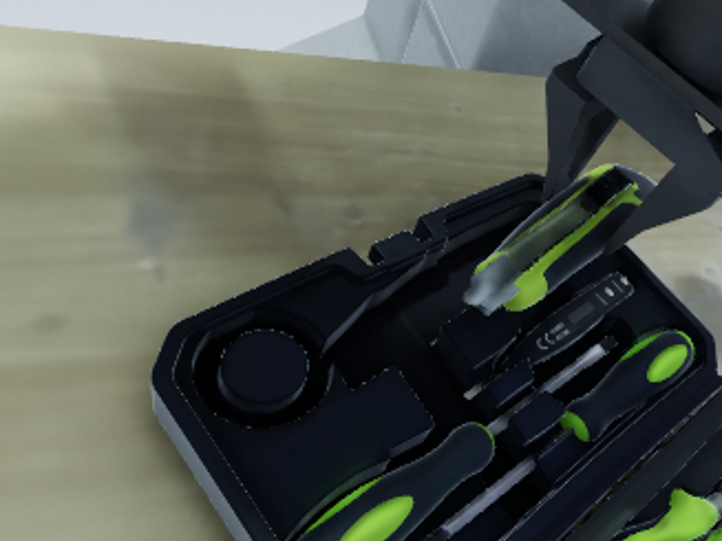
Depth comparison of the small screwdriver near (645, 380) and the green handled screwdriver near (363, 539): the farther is the small screwdriver.
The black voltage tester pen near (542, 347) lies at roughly 330mm from the camera.
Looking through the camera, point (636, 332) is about 349mm away.
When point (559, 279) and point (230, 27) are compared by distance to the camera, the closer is point (559, 279).
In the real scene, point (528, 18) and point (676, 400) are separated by 353mm, point to point.
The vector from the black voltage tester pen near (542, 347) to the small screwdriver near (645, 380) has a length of 54mm.
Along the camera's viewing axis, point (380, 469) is 288mm out.
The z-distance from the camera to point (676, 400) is 323mm.
